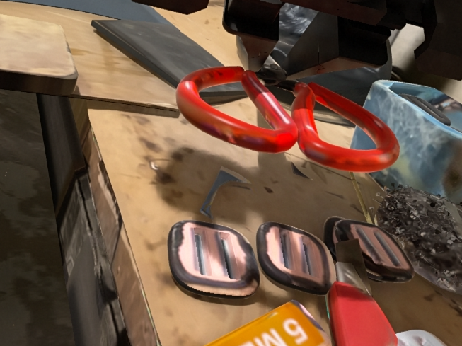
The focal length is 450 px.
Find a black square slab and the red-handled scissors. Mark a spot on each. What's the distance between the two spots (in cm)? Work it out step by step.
Black square slab: pixel (177, 48), depth ≈ 41.6 cm
Red-handled scissors: pixel (256, 90), depth ≈ 23.5 cm
Difference across the image ≈ 8.3 cm
Depth difference = 41.6 − 23.5 = 18.1 cm
Distance = √(difference across the image² + depth difference²) = √(8.3² + 18.1²) = 19.9 cm
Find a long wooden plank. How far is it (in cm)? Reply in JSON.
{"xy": [41, 53], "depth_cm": 27.5}
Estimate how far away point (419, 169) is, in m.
0.338
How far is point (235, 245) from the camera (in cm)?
22.9
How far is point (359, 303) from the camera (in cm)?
20.8
